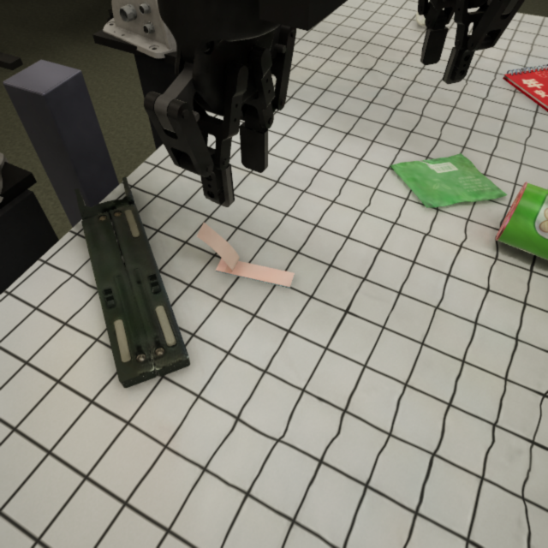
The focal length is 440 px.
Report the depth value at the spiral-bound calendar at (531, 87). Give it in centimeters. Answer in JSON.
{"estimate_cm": 68.3}
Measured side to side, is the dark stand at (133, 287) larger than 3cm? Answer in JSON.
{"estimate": true}
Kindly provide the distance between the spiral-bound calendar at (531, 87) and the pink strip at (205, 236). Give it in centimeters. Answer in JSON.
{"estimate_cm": 58.7}
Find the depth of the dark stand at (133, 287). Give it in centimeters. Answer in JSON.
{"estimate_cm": 42.3}
